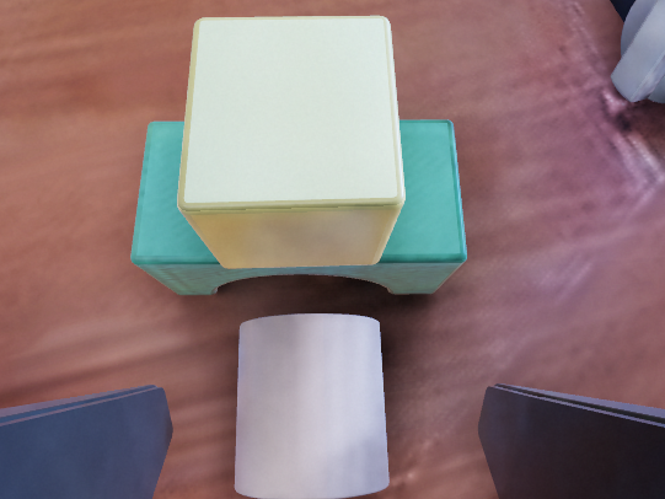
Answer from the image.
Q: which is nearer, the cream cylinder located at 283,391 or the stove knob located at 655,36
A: The cream cylinder.
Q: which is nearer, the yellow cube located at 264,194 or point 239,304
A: The yellow cube located at 264,194.
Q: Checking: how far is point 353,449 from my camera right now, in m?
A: 0.083 m.
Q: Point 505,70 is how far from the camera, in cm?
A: 13.7 cm.
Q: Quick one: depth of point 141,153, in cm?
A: 12.9 cm.
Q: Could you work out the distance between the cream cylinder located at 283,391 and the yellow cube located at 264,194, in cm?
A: 3.9 cm.
